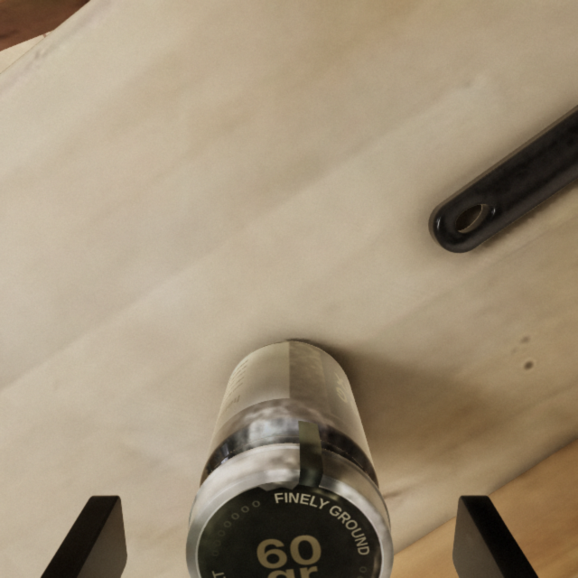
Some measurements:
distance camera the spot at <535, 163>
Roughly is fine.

16 centimeters

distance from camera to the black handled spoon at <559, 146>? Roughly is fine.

16 centimeters

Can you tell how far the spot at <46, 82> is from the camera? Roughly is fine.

17 centimeters

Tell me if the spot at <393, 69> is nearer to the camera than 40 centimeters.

yep

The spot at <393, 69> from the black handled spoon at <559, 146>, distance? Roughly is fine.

6 centimeters

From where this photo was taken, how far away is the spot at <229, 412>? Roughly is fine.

15 centimeters

